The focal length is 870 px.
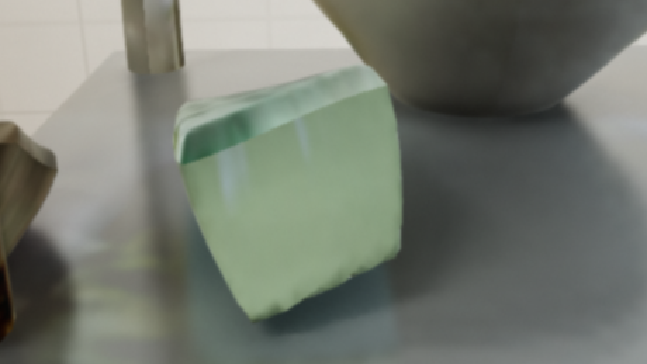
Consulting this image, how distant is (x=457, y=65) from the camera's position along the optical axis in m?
0.327

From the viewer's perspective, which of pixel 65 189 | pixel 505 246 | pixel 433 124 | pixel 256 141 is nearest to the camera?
pixel 256 141

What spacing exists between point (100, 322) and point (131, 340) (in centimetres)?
1.3

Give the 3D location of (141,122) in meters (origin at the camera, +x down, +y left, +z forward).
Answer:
(-0.024, 0.074, 0.356)

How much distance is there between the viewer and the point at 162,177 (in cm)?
30.3

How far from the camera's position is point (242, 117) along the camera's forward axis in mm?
238

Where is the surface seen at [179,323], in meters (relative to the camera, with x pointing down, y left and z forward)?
(0.035, 0.036, 0.219)

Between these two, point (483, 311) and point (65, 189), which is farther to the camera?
point (65, 189)

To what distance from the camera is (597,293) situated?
0.229 meters

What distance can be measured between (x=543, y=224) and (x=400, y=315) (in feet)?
0.225

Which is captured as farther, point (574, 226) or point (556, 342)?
point (574, 226)

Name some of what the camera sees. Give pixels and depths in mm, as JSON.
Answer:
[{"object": "pale green block", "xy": [290, 224], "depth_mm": 216}]

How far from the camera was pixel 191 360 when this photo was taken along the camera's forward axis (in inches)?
8.09

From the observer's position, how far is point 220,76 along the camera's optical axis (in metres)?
0.413

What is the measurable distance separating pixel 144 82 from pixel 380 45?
0.127 m

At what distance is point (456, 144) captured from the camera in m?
0.328

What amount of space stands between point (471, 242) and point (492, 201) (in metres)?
0.030

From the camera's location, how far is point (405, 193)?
0.944 feet
